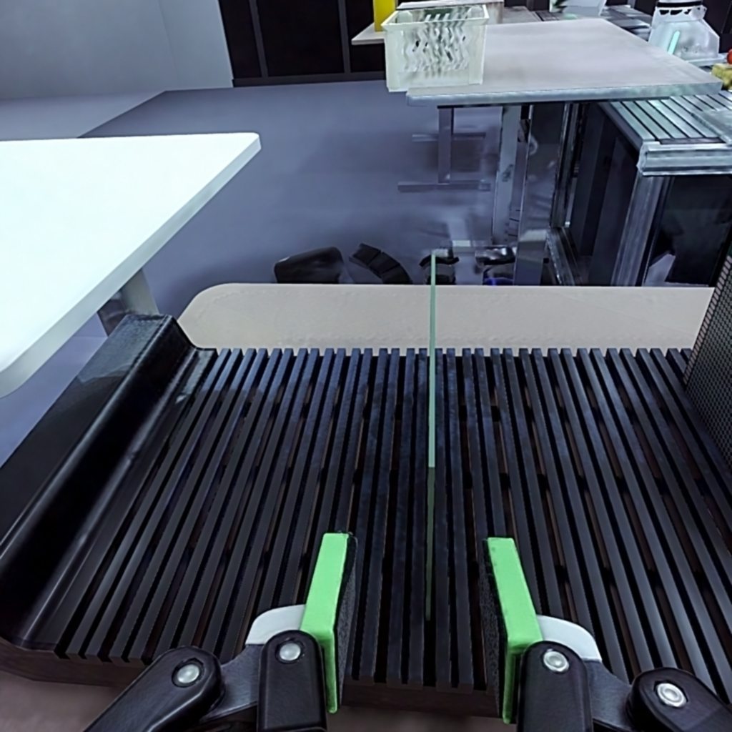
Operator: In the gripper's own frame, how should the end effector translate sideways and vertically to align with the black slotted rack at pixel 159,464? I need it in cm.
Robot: left 12.0 cm, down 2.2 cm
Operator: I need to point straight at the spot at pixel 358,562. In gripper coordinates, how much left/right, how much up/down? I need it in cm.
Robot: left 2.1 cm, down 3.3 cm
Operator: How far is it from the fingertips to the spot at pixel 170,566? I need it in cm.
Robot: approximately 10.8 cm
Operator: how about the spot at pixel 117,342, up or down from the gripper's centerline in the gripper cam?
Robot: up
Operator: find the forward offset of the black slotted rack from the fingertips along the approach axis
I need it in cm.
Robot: approximately 9.5 cm
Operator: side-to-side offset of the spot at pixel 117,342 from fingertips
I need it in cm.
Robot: left 16.0 cm
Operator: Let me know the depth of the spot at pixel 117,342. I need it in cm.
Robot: approximately 29.1 cm
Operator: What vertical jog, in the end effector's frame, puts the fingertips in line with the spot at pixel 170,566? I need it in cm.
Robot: down 3.7 cm
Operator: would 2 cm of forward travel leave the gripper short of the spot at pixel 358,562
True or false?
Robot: true
